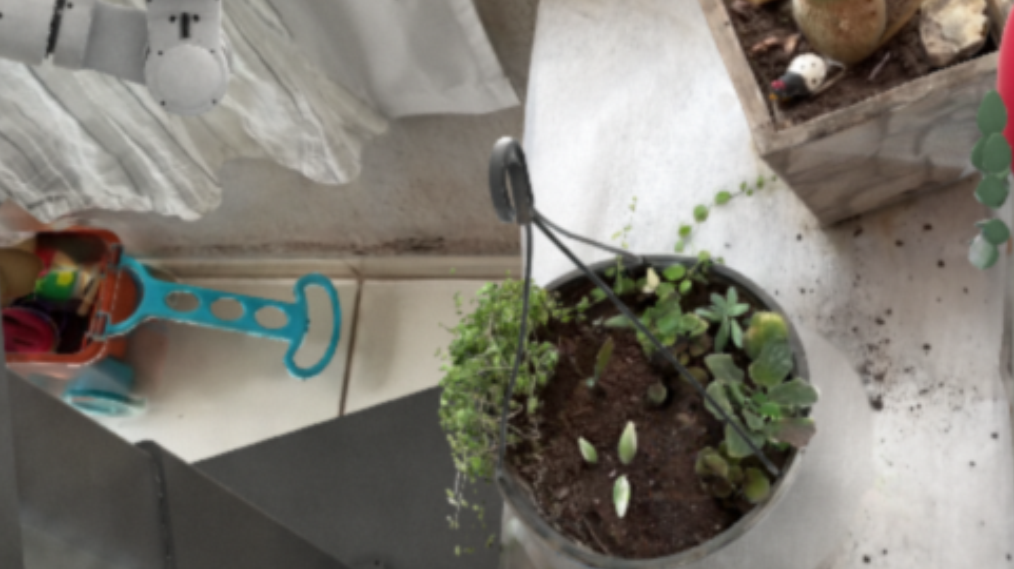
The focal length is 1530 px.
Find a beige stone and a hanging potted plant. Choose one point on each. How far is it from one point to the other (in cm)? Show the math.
Beige stone: at (962, 7), depth ~ 108.3 cm
Hanging potted plant: at (715, 458), depth ~ 112.1 cm
Difference in the image plane ~ 36.3 cm
Depth difference = 112.1 - 108.3 = 3.8 cm
Total distance = sqrt(difference in the image plane**2 + depth difference**2) = sqrt(36.3**2 + 3.8**2) = 36.5 cm
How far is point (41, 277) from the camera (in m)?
2.295
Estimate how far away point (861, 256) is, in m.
1.283
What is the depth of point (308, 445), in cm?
195.8
